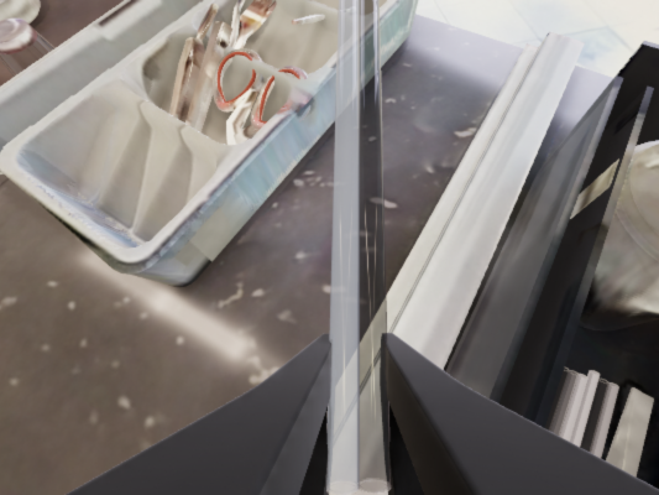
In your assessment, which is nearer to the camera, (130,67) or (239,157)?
(239,157)

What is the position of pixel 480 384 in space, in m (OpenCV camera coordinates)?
(0.068, 0.062, 0.140)

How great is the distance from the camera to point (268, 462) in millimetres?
26

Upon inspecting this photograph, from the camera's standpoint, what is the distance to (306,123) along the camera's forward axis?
0.923 ft

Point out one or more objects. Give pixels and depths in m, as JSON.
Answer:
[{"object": "metal rail", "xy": [460, 253], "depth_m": 0.232}, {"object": "scissors", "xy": [239, 115], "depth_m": 0.282}, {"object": "translucent straw", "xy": [339, 331], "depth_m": 0.064}]

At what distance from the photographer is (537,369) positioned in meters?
0.136

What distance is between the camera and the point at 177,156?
0.265 m

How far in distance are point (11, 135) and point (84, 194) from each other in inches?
3.94

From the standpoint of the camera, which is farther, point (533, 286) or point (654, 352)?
point (654, 352)

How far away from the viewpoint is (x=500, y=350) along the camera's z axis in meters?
0.138

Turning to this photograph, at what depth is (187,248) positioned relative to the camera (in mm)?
235

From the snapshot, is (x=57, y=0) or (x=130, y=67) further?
(x=57, y=0)

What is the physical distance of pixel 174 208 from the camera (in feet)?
0.878

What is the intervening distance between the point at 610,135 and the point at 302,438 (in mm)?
272

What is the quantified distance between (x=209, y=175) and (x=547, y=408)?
25.6 cm

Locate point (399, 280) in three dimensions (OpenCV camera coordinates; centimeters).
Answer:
(5.5, 2.5, 24.6)

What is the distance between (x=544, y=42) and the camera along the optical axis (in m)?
0.318
